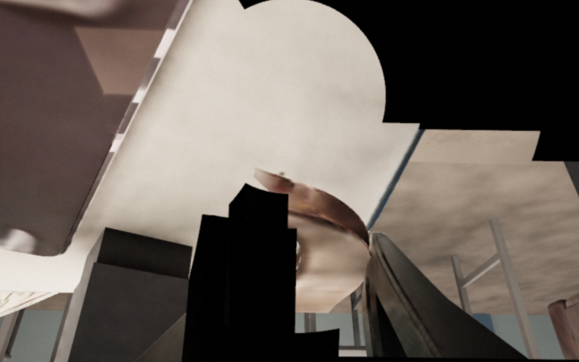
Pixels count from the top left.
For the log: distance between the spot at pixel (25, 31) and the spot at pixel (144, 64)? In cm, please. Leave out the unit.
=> 2.1
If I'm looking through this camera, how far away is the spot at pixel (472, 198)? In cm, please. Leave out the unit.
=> 168.9
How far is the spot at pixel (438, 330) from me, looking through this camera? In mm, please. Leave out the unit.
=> 71
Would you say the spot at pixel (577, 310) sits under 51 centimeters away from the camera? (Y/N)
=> Y.
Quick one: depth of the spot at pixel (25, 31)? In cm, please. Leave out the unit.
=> 7.6
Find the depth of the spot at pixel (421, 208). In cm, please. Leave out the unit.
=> 176.0
